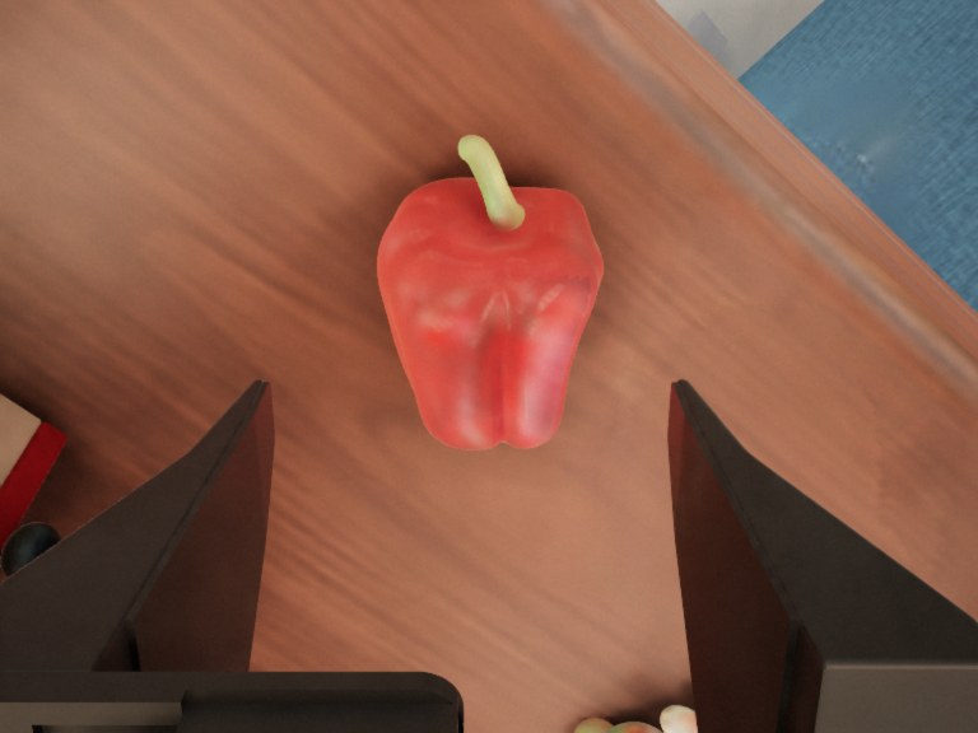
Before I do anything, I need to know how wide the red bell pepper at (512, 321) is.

48 millimetres

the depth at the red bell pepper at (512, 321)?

235 millimetres

